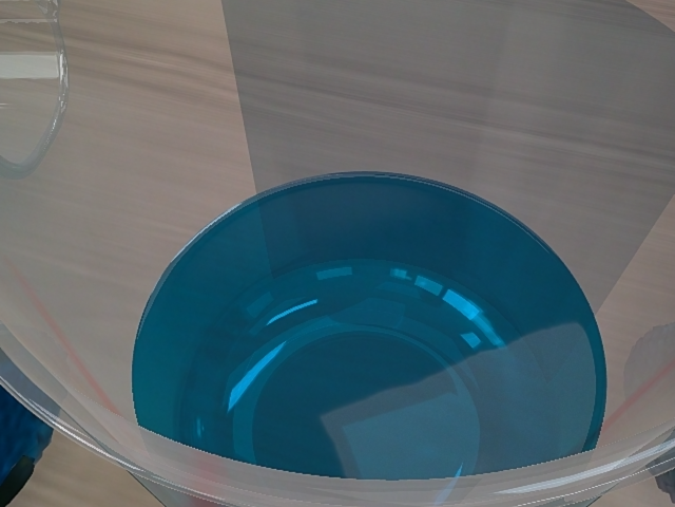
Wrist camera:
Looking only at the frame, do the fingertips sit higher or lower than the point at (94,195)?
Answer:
lower
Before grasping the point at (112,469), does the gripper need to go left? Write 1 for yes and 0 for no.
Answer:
1
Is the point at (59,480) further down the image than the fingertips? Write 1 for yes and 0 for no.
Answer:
1
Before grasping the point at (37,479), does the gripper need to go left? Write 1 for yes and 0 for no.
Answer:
1
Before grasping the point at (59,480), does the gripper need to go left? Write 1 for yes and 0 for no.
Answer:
1
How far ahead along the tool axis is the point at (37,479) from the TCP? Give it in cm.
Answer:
~0.6 centimetres
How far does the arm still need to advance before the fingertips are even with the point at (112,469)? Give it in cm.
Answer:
~0.8 centimetres
